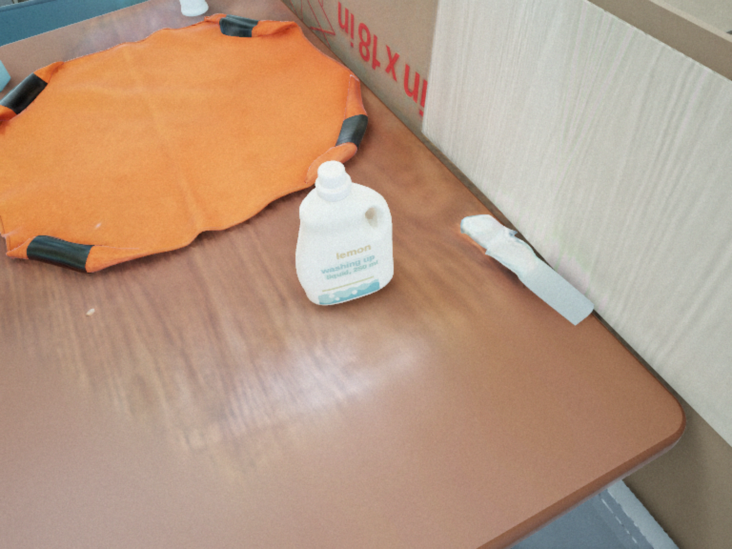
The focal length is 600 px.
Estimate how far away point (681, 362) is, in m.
0.31
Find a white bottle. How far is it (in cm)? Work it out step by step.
Location: (355, 242)
Opposite edges: (296, 245), (391, 241)
Size in pixels = sqrt((391 - 296)^2 + (245 - 241)^2) = 95 px
Actual size: about 5.4 cm
Depth = focal length * actual size / size in pixels = 600 * 5.4 / 95 = 34.1 cm
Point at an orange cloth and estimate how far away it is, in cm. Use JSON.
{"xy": [143, 121], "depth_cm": 51.1}
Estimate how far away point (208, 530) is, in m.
0.29
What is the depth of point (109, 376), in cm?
35.1
